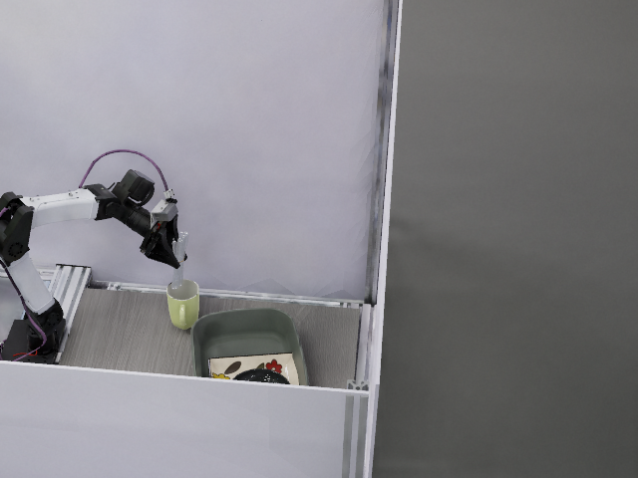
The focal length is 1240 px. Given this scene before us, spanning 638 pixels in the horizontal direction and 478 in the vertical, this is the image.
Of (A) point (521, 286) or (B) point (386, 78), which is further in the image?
(A) point (521, 286)

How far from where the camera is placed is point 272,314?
302.5cm

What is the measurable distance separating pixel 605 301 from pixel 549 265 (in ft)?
0.82

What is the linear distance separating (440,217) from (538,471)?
122.4 cm

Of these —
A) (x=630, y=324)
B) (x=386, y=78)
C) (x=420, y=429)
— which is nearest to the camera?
(x=386, y=78)

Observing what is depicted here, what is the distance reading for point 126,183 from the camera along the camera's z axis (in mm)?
2882

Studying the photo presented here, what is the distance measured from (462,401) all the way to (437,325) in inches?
13.88

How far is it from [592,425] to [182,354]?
4.917 feet

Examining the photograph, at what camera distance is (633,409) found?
12.870 feet

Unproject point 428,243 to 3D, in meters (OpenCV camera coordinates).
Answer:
(0.398, 0.016, 4.524)

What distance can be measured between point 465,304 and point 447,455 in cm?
68.6

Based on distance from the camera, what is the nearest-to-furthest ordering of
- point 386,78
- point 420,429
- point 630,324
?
point 386,78 < point 420,429 < point 630,324

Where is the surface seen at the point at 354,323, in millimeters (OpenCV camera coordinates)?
(88, 210, 3096)

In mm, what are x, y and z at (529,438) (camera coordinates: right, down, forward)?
(650, 616, 3819)

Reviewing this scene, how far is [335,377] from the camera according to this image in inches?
116.16

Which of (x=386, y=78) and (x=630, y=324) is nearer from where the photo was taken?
(x=386, y=78)

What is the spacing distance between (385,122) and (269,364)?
0.64 metres

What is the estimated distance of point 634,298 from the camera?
4.33 m

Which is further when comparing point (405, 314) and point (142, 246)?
point (405, 314)

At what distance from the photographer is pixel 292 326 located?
2.98 metres

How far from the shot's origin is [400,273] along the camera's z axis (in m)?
4.39

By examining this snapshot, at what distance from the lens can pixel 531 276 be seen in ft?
14.44

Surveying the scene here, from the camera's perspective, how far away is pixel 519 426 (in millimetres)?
3856
